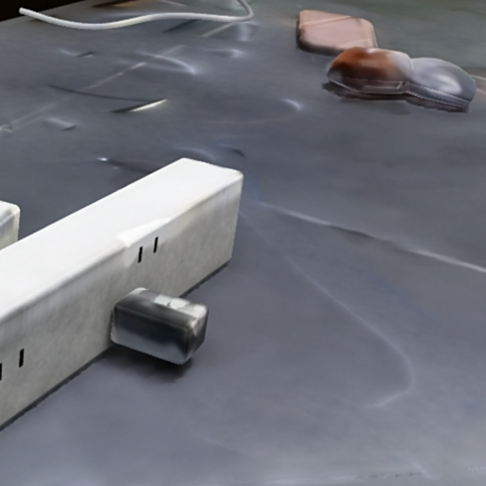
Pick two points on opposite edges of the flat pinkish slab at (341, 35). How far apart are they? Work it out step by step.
True span ≈ 7.2 cm
Edge pixels: (298, 29), (375, 40)
Apparent span = √((375 - 298)² + (40 - 29)²) = 78 px
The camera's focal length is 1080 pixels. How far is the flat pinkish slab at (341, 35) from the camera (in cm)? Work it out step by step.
Depth = focal length × true span / apparent span = 1080 × 7.2 / 78 = 99.7 cm
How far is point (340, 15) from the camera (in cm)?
104.8
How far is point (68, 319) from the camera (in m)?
0.425
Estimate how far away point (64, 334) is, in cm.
42.6
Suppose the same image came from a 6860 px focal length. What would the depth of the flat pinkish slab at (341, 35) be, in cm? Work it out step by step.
Depth = focal length × true span / apparent span = 6860 × 7.2 / 78 = 633.2 cm
